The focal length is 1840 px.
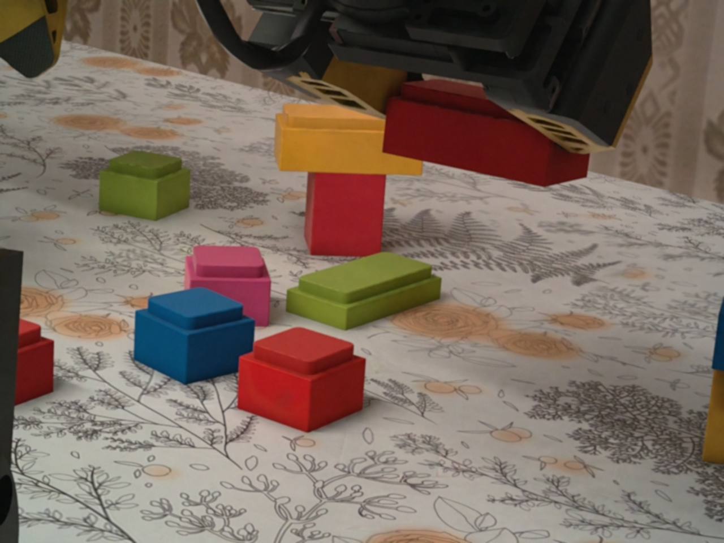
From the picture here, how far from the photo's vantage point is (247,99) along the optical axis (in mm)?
1132

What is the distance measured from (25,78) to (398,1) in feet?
2.132

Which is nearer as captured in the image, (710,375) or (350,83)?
(350,83)

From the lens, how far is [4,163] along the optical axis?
3.090ft

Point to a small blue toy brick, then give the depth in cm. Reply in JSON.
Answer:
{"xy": [203, 339], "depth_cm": 65.6}

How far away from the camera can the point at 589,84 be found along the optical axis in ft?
1.802

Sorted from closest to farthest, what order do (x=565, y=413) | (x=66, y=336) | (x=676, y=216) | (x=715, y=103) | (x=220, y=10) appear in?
(x=220, y=10), (x=565, y=413), (x=66, y=336), (x=676, y=216), (x=715, y=103)

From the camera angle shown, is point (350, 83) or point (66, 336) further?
point (66, 336)

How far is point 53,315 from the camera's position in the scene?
28.27 inches

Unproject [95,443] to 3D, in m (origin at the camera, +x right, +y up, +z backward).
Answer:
(-0.087, -0.056, -0.599)

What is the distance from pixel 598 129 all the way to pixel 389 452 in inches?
5.12

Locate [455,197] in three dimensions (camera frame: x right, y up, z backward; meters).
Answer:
(0.048, 0.038, -0.938)

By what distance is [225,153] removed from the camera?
0.994 metres

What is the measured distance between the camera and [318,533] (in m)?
0.545

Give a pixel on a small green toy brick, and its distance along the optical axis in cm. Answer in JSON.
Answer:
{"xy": [139, 177], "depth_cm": 85.6}

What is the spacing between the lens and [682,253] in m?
0.866

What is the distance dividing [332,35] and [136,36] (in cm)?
76.4

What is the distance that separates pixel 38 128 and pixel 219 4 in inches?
21.42

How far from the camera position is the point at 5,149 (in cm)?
97.0
